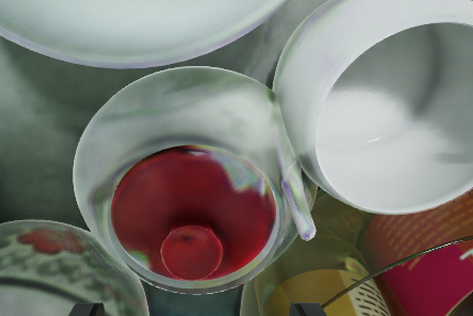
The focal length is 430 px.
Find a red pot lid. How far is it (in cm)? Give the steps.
Pixel: (229, 206)
Edge pixels: (107, 216), (279, 216)
Size in pixels = 279 - 107 = 172 px
True size ≈ 7.9 cm
Depth = focal length * true size / size in pixels = 430 * 7.9 / 172 = 19.8 cm
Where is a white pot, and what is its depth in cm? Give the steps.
Pixel: (144, 122)
Edge pixels: (144, 77), (238, 286)
Size in pixels = sqrt((238 - 144)^2 + (286 - 77)^2) = 229 px
True size ≈ 11.6 cm
Depth = focal length * true size / size in pixels = 430 * 11.6 / 229 = 21.8 cm
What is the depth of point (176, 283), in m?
0.220
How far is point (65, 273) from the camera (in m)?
0.246
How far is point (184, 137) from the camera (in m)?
0.193
